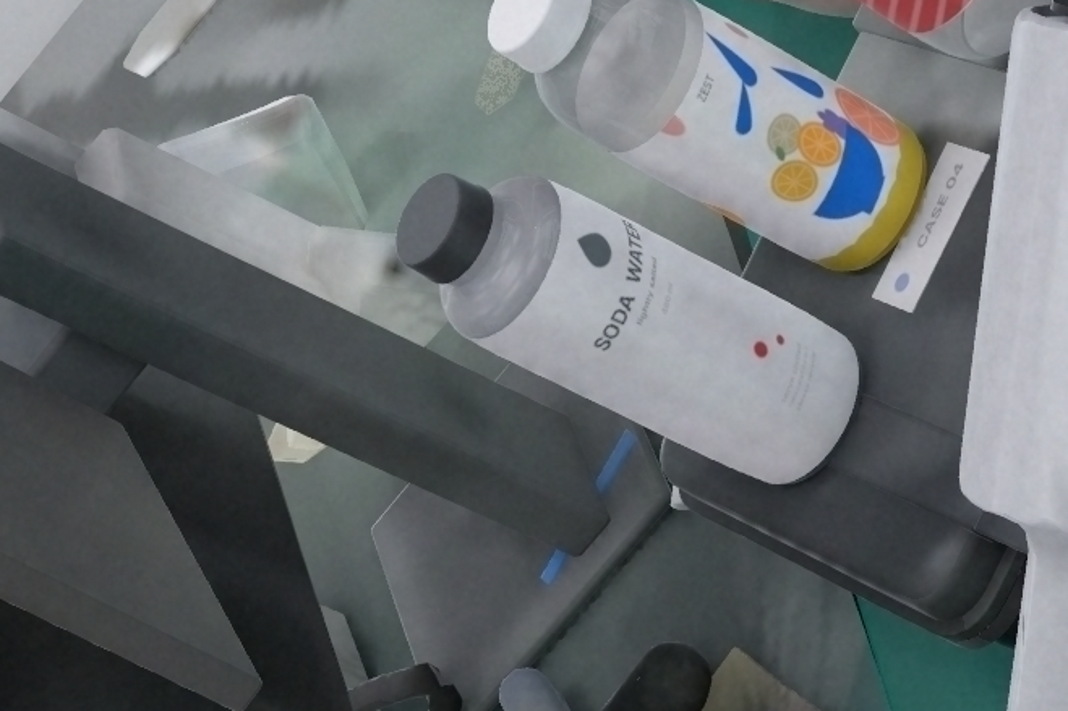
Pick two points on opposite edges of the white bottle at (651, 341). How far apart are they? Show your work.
Physical size ≈ 6.5 cm
Edge pixels: (616, 412), (695, 254)
Size in pixels = sqrt((695 - 616)^2 + (412 - 254)^2) = 177 px
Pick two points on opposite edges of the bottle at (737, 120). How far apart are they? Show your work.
Physical size ≈ 6.5 cm
Edge pixels: (695, 198), (777, 47)
Size in pixels = sqrt((777 - 695)^2 + (198 - 47)^2) = 172 px
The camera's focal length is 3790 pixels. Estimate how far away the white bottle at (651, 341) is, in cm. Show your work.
Distance = focal length * physical size / size in pixels = 3790 * 6.5 / 177 = 139.2 cm
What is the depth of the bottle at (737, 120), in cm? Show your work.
Distance = focal length * physical size / size in pixels = 3790 * 6.5 / 172 = 143.2 cm
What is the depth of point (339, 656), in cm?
185.5
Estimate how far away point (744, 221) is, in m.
1.443
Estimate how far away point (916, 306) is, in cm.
143.9
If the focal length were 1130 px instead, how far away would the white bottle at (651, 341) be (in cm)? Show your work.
Distance = focal length * physical size / size in pixels = 1130 * 6.5 / 177 = 41.5 cm
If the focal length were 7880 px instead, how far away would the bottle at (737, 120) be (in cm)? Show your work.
Distance = focal length * physical size / size in pixels = 7880 * 6.5 / 172 = 297.8 cm
